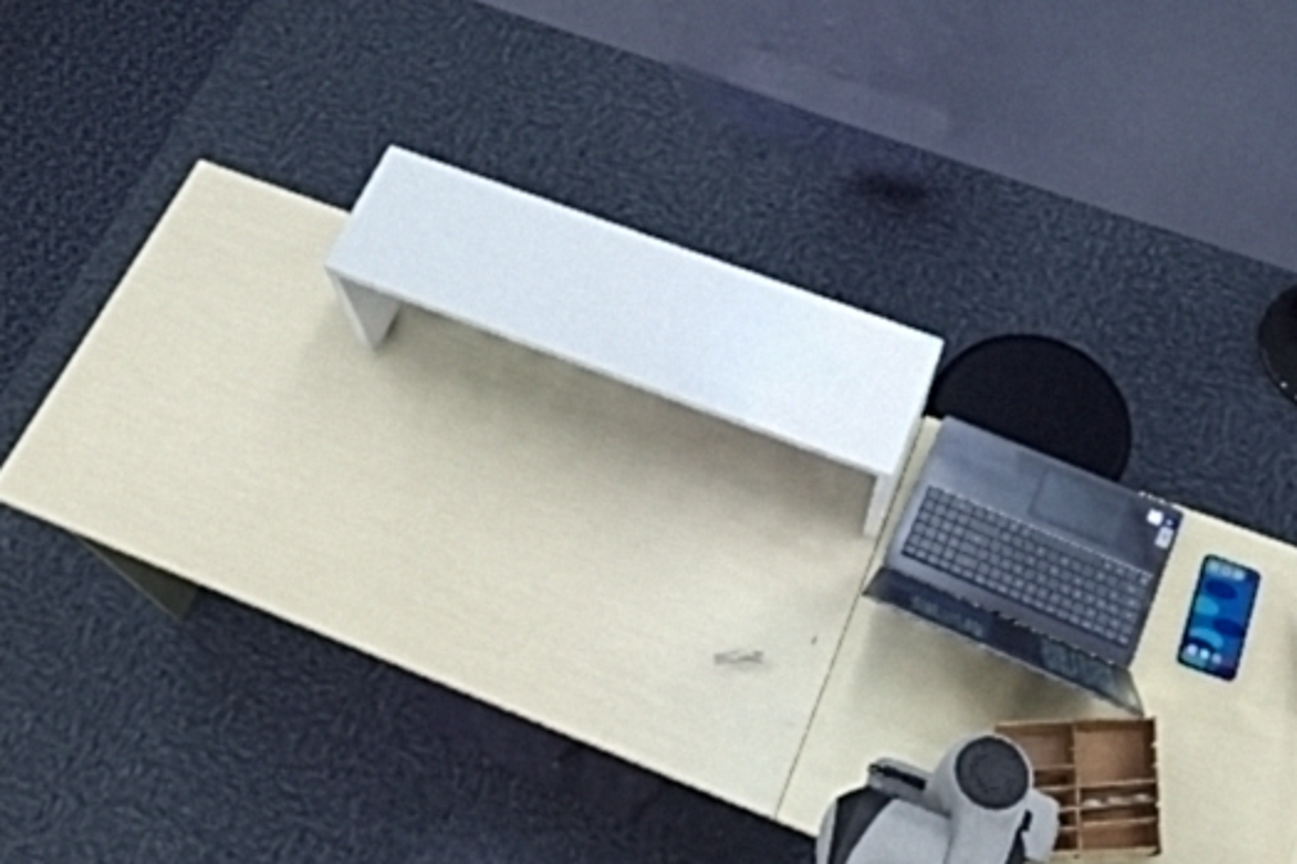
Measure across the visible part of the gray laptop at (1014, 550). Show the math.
Physical size ≈ 35.7 cm
Opposite edges: (906, 504), (1150, 609)
Apparent size = √((1150 - 906)² + (609 - 504)²) = 266 px
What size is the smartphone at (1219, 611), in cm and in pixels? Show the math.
Physical size ≈ 16.2 cm
Opposite edges: (1204, 672), (1232, 562)
Apparent size = √((1232 - 1204)² + (672 - 562)²) = 114 px
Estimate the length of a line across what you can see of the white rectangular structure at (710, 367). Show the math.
Physical size ≈ 80.0 cm
Opposite edges: (344, 229), (910, 442)
Apparent size = √((910 - 344)² + (442 - 229)²) = 605 px
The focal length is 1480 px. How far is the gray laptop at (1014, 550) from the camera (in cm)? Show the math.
Depth = focal length × physical size / apparent size = 1480 × 35.7 / 266 = 198.6 cm
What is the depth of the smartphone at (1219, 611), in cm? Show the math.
Depth = focal length × physical size / apparent size = 1480 × 16.2 / 114 = 210.3 cm
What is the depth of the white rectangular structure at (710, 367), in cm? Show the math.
Depth = focal length × physical size / apparent size = 1480 × 80.0 / 605 = 195.7 cm
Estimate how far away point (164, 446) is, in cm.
213.0
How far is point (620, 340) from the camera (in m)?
1.909
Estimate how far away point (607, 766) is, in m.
2.659
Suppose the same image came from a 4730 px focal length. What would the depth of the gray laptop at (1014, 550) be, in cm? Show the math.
Depth = focal length × physical size / apparent size = 4730 × 35.7 / 266 = 634.8 cm
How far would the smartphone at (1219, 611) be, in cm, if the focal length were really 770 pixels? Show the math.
Depth = focal length × physical size / apparent size = 770 × 16.2 / 114 = 109.4 cm
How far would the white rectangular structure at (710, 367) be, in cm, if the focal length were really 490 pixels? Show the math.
Depth = focal length × physical size / apparent size = 490 × 80.0 / 605 = 64.8 cm
